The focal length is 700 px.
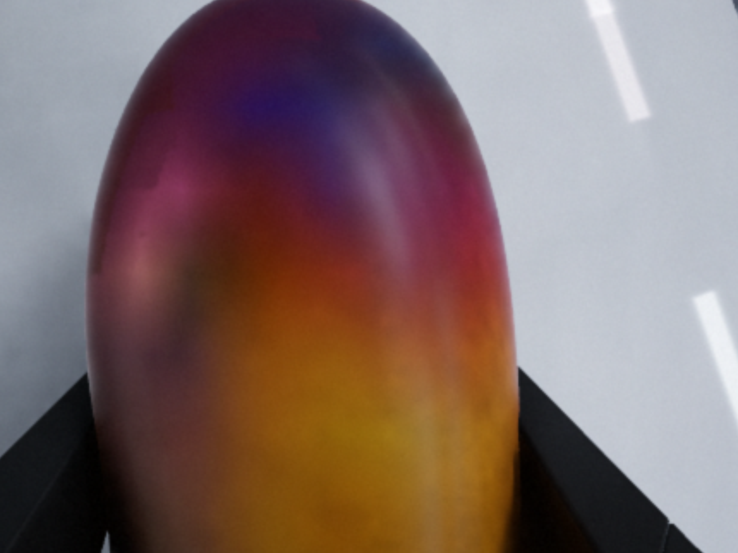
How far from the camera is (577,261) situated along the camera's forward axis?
21.5cm

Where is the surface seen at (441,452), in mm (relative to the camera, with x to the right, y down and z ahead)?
(9, 21, 85)

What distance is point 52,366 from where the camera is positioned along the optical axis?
0.531ft

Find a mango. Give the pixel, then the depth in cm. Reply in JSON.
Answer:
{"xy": [366, 217], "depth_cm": 8.5}

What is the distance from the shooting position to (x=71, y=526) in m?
0.09

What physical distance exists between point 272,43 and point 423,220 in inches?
1.21

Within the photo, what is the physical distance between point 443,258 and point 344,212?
14mm

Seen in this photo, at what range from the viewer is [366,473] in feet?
0.27

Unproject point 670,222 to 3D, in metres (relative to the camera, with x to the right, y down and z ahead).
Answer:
(0.094, -0.017, 0.228)

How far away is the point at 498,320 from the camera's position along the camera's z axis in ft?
0.31

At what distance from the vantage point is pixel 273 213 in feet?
0.28

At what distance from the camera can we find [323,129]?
87 mm

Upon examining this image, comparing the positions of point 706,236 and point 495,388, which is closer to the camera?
point 495,388

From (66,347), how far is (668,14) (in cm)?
21.6

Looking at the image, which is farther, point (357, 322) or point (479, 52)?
point (479, 52)

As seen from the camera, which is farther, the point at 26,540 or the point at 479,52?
the point at 479,52

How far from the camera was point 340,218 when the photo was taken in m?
0.09

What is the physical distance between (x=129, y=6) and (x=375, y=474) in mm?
149
